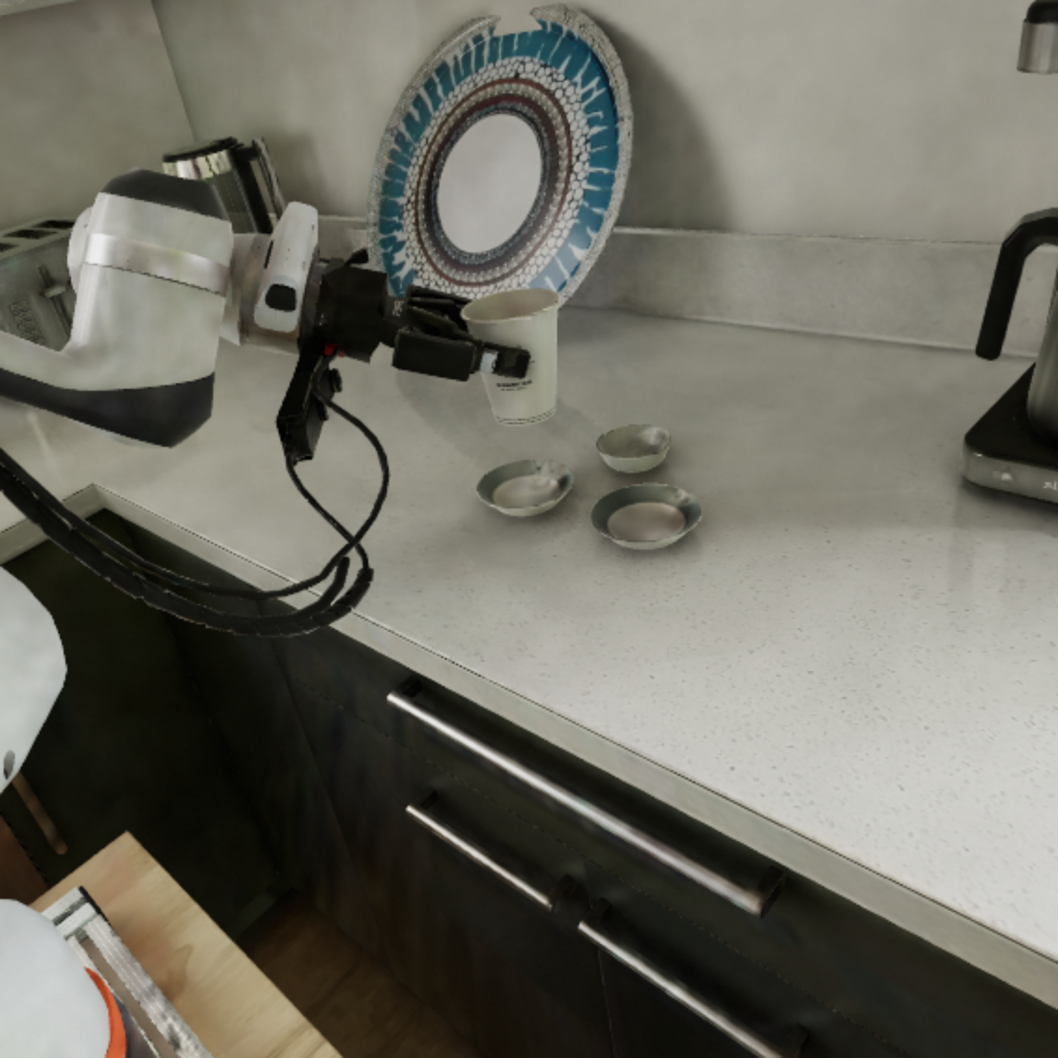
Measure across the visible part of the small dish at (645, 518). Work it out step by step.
Physical size ≈ 8.8 cm
Edges: (591, 516), (700, 516)
Size in pixels = 700 − 591 = 109 px
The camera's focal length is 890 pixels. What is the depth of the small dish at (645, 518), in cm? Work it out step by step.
Depth = focal length × physical size / size in pixels = 890 × 8.8 / 109 = 71.9 cm
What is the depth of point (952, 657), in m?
0.569
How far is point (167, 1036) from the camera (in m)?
0.592
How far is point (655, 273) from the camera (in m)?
1.121
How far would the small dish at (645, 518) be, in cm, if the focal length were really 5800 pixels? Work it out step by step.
Depth = focal length × physical size / size in pixels = 5800 × 8.8 / 109 = 468.3 cm
